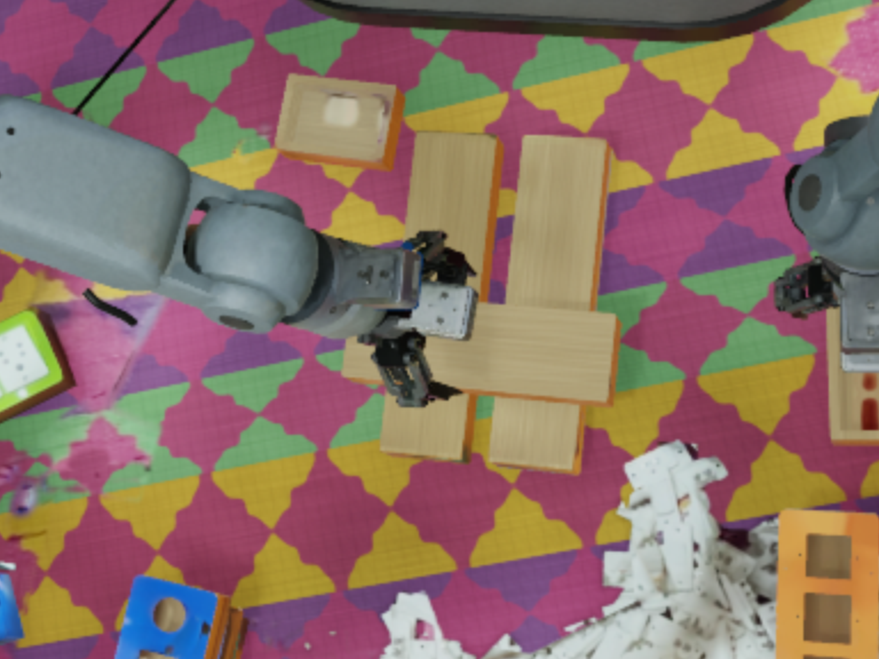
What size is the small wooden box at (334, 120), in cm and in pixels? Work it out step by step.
True span ~ 11.6 cm
Opposite edges: (279, 114), (400, 129)
Apparent span = sqrt((400 - 279)**2 + (129 - 114)**2) = 122 px
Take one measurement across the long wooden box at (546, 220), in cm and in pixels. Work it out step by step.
True span ~ 8.0 cm
Opposite edges: (515, 217), (604, 226)
Apparent span = sqrt((604 - 515)**2 + (226 - 217)**2) = 89 px
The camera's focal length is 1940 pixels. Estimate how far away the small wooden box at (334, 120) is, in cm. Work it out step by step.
Distance = focal length * true span / apparent span = 1940 * 11.6 / 122 = 184.5 cm
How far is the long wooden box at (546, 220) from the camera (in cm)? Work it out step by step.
Distance = focal length * true span / apparent span = 1940 * 8.0 / 89 = 174.4 cm
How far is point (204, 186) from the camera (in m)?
1.402
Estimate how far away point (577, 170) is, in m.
1.753
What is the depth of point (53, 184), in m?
1.343
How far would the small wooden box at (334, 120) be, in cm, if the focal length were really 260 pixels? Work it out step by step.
Distance = focal length * true span / apparent span = 260 * 11.6 / 122 = 24.7 cm
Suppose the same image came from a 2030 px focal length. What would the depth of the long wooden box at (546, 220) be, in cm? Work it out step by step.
Distance = focal length * true span / apparent span = 2030 * 8.0 / 89 = 182.5 cm
